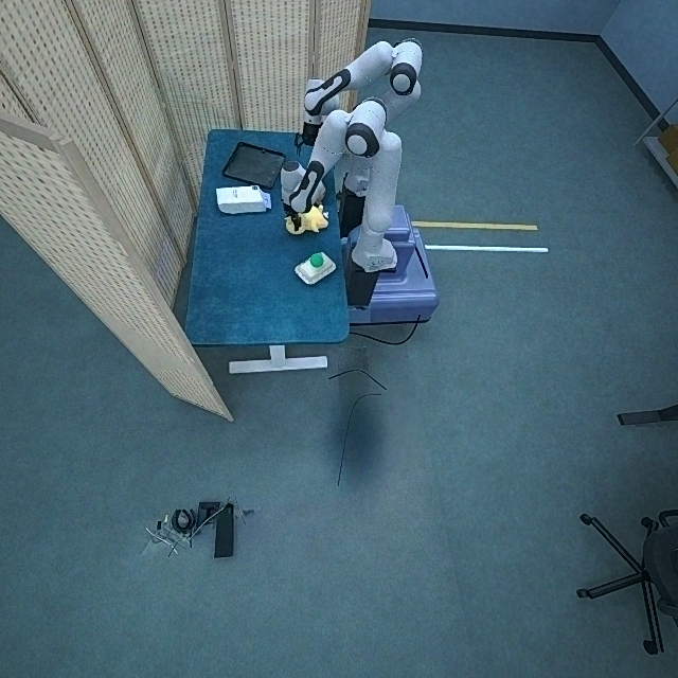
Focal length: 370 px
Work out how far the white soft pack at [244, 198] is from the camera's viewpoint.
1.84 m.
Camera distance of the black tray at [250, 170]?
2.02 m.
Distance of the white soft pack at [244, 198] relative to the black tray at [250, 170]?
0.29 m.
How far does the camera sit from the spot at pixel [343, 59]?
2.51 m.
The spot at pixel [265, 196] closer than 1 m to the lens? Write 1 for yes and 0 for no.
0
I'm trying to figure out if the spot at pixel [290, 29] or the spot at pixel [385, 254] is closer to the camera. Which?
The spot at pixel [385, 254].
